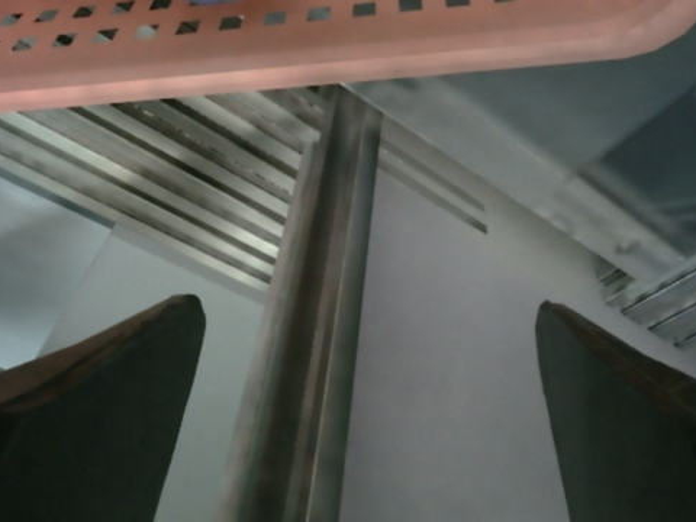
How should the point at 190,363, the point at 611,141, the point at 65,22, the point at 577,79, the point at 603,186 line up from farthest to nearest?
the point at 603,186, the point at 611,141, the point at 577,79, the point at 65,22, the point at 190,363

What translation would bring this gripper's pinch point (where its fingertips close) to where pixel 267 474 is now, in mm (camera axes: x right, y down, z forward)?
(-28, 55, 36)

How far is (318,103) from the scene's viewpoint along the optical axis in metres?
0.322

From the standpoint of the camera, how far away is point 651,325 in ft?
1.356

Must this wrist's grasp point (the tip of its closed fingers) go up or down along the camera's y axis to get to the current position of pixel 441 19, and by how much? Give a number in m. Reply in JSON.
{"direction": "up", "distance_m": 0.086}

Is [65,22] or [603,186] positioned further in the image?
[603,186]

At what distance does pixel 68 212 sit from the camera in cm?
37.0

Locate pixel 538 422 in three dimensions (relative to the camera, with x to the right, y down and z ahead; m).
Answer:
(0.092, 0.078, 0.285)

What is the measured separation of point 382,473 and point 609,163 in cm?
19.9

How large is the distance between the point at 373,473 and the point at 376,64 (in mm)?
140

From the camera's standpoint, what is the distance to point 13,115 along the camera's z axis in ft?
1.058

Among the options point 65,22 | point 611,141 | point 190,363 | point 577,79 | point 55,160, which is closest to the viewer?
point 190,363

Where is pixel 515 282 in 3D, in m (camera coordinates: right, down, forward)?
(0.097, 0.012, 0.343)

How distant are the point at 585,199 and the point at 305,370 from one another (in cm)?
20.0

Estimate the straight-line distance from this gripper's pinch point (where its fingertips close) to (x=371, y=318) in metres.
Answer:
0.118

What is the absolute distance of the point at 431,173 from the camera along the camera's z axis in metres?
0.353

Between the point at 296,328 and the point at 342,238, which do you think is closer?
the point at 296,328

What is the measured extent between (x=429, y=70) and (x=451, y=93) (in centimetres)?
10.3

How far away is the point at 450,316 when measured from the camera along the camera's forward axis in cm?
29.1

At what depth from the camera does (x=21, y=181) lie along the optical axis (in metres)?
0.360

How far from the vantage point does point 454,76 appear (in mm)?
280

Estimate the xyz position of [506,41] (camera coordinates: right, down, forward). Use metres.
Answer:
(0.049, -0.067, 0.182)

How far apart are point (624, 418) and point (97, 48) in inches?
8.18

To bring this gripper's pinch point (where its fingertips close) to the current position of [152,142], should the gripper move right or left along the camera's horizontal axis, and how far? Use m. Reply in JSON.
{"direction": "left", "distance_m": 0.107}

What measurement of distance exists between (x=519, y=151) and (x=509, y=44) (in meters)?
0.132

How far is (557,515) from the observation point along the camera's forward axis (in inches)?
10.17

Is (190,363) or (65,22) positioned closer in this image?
(190,363)
